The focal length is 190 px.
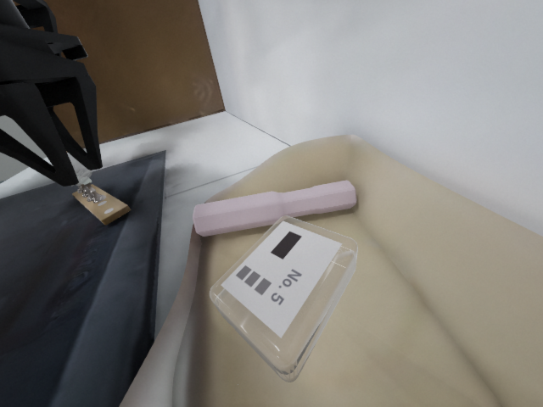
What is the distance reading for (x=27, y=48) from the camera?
0.11 meters

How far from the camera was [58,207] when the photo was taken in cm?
20.2

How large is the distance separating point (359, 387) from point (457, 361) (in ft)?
0.11

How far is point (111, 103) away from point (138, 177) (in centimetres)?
36.3

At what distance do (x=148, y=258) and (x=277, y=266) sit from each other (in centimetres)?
9.9

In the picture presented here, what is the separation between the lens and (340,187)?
127 millimetres

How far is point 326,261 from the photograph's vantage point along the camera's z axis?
0.253ft

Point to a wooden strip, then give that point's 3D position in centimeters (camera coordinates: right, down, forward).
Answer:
(100,210), at (-16.4, 0.7, 16.4)

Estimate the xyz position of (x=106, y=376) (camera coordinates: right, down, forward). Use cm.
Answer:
(-7.0, 7.3, 7.2)

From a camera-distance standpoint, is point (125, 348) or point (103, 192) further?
point (103, 192)

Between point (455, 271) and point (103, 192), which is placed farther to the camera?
point (103, 192)

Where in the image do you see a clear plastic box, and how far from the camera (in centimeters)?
(293, 256), 8.1 centimeters

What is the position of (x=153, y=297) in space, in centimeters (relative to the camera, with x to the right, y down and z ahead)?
(-6.6, 5.2, 9.9)

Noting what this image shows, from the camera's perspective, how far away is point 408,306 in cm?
8.5

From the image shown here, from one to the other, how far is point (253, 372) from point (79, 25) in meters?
0.65

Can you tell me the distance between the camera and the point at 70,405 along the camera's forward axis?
0.216ft

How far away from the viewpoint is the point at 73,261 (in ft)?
0.42

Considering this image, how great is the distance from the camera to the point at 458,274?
0.256 feet

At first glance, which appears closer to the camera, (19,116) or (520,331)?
(520,331)
